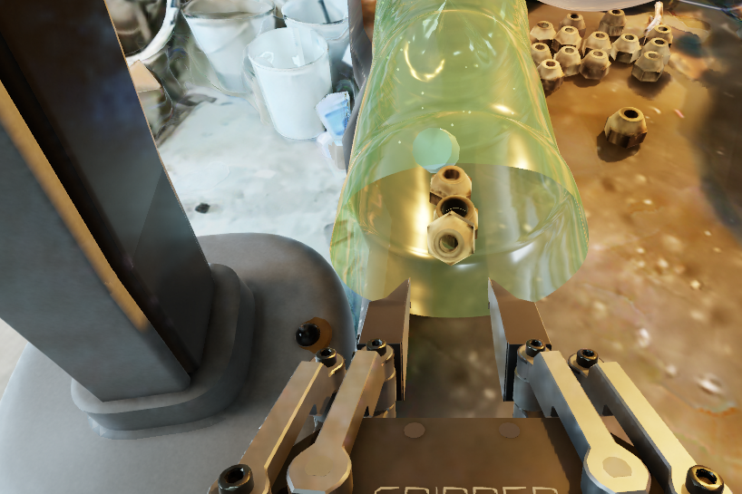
Move the jaws to point at the brass nut @ (618,129): how far each way? In centimeters, please. Digits only. Positive means right and down.
(11.6, -4.3)
how much left or right till im lined up with pixel (100,95)
In centimeters, please. Digits only. Positive means right.
-29.5
How far in front of the tool tip does the brass nut @ (618,129) sit along the gripper's pointing direction, ignoring sideways offset? In centimeters, please. Digits only.
14.2
Looking at the image, is pixel (76,215) situated on the gripper's left or right?
left
Is the gripper going to be short of pixel (76,215) even after moving 40 centimetres in the direction it points? Answer yes or no.
no
